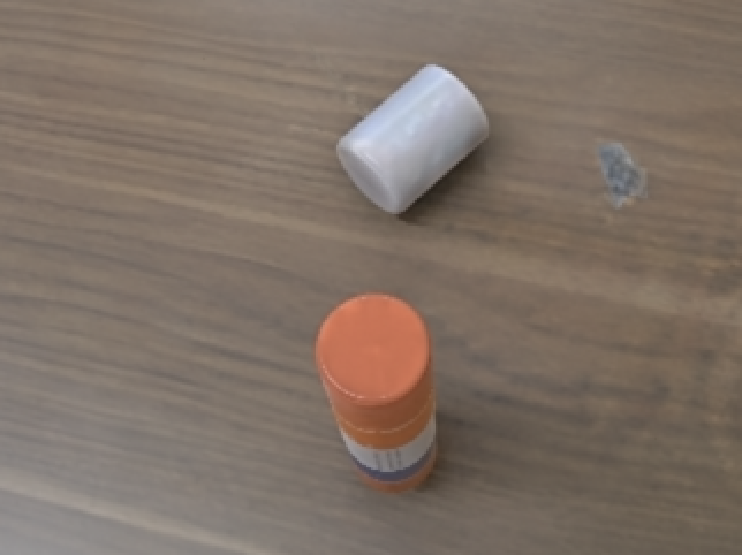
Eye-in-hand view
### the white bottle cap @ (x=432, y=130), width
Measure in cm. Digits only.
3.2

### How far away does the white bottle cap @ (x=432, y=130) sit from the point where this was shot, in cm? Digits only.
35.4

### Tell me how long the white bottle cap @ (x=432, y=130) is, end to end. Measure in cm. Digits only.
5.1

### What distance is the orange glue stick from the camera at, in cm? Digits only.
27.6

